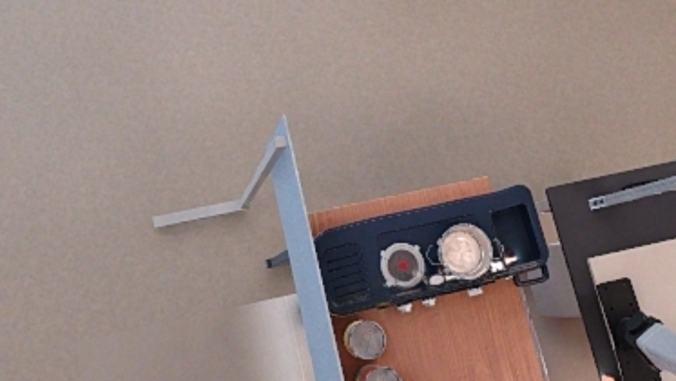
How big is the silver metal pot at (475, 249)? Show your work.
Physical size ≈ 9.6 cm
Edge pixels: (442, 239), (490, 263)
Apparent size = sqrt((490 - 442)^2 + (263 - 239)^2) = 54 px
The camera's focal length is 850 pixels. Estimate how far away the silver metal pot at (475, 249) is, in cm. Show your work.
Depth = focal length * physical size / apparent size = 850 * 9.6 / 54 = 151.1 cm
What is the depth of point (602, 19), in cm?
258.9
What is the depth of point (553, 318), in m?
2.157
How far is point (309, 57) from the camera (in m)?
2.460
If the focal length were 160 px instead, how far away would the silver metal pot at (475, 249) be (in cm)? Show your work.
Depth = focal length * physical size / apparent size = 160 * 9.6 / 54 = 28.4 cm
